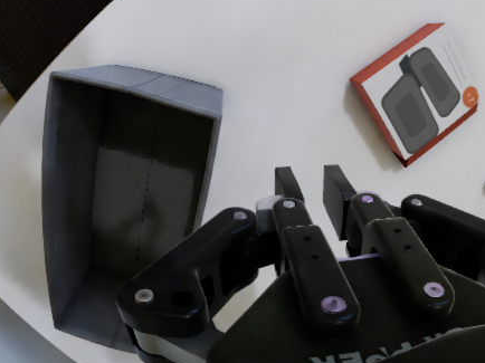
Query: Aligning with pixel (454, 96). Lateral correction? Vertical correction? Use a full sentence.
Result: The end effector points straight at pixel (454, 96) after shifting 21.5 cm to the right and 1.2 cm up.
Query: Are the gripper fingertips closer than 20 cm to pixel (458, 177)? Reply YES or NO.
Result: NO.
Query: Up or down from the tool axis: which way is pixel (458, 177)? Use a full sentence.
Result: For pointing at pixel (458, 177), the required vertical shift in gripper coordinates is down.
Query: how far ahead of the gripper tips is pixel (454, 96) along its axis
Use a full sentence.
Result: The remaining forward travel before the fingers are even with pixel (454, 96) is 19.2 cm.
